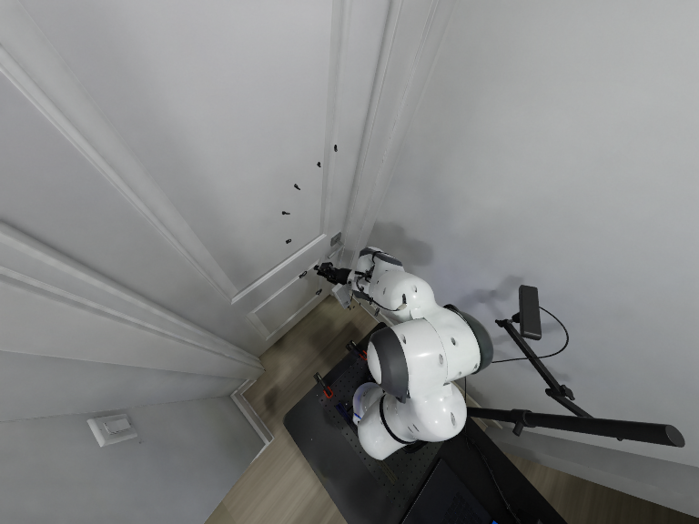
Query: Please verify whether the lens is less than 20 centimetres from the spot at x=541, y=38.
Result: nope
Query: How far into the scene is the spot at x=390, y=338, counting from the camera? Reply in plain English.
Result: I'd estimate 36.1 centimetres.
Query: depth of the spot at x=527, y=267
Reply in plain English.
Result: 77.2 centimetres or so.
